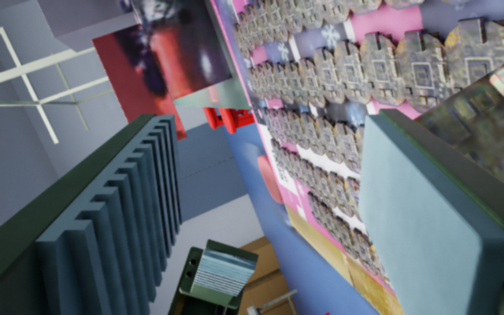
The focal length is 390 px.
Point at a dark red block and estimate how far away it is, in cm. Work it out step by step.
Location: (181, 47)
Endpoints: (152, 50), (214, 26)
Size in the image = √((214 − 152)² + (50 − 26)²) = 66 px
Real size ≈ 17.0 cm
Distance from the camera = focal length × real size / size in the image = 390 × 17.0 / 66 = 100.5 cm
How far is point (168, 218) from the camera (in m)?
0.076
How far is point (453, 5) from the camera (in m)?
0.229
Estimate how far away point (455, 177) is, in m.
0.049
